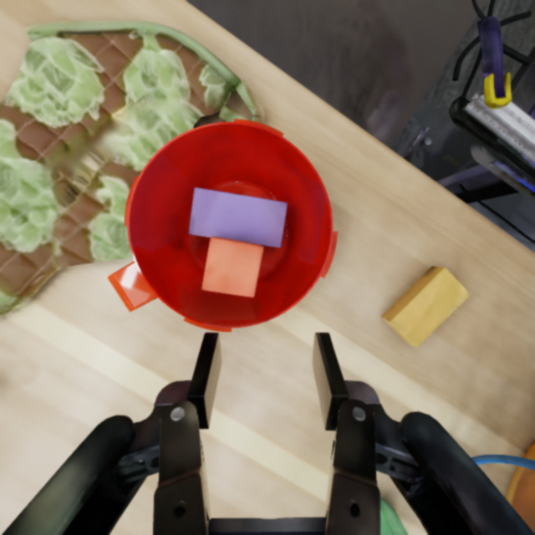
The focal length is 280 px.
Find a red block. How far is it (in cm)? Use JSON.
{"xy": [225, 274], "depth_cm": 18.4}
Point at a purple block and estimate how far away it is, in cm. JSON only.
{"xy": [228, 209], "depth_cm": 22.0}
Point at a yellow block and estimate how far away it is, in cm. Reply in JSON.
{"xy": [405, 318], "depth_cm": 25.9}
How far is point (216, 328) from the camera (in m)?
0.19
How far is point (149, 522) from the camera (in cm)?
28.1
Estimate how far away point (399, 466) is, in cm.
9.0
